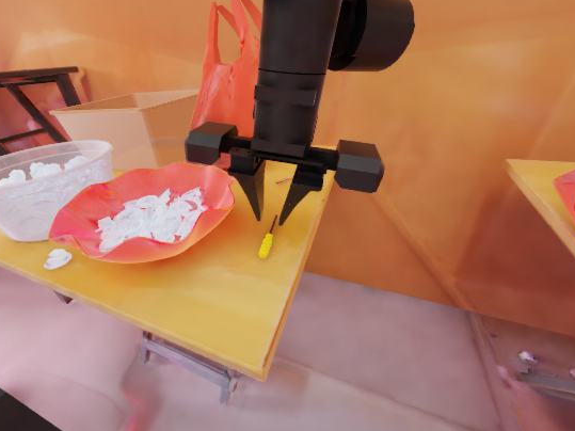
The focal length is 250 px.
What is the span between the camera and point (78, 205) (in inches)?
11.91

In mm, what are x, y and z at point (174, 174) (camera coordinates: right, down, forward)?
(-199, -70, 396)

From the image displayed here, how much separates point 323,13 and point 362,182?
0.125 meters

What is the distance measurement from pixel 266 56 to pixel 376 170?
12.6 centimetres

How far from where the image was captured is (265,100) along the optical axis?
205mm

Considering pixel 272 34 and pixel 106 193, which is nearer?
pixel 272 34

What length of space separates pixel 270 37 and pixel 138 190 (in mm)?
315

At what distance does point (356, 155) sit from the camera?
230 mm

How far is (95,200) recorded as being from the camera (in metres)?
0.321

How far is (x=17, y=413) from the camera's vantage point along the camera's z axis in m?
0.166

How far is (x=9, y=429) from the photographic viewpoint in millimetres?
160

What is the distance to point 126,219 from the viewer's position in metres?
0.309

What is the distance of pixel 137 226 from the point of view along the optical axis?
0.306 meters

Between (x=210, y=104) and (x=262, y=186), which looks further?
(x=210, y=104)

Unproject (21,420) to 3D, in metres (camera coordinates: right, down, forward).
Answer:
(-0.237, 0.183, 0.169)

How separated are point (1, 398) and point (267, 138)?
313 mm
